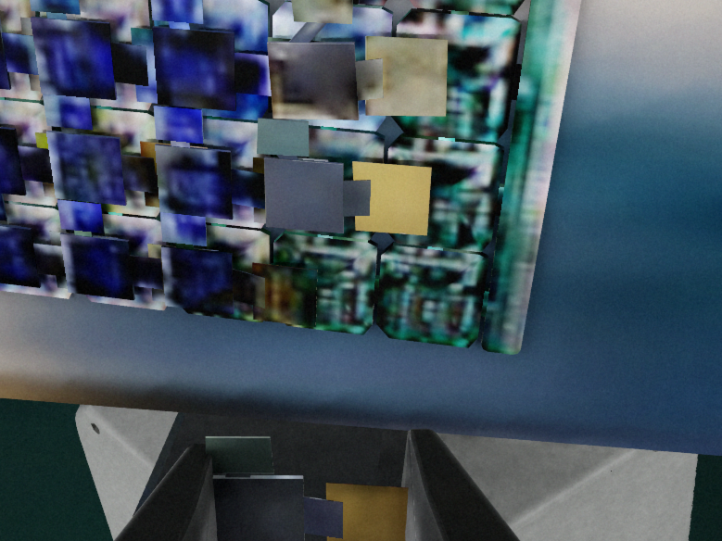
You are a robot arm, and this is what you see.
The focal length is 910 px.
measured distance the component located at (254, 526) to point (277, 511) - 0.4 cm
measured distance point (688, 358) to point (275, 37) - 8.4 cm
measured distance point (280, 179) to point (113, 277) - 3.7 cm
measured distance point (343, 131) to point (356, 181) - 0.8 cm
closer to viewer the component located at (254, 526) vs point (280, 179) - The component located at (254, 526)
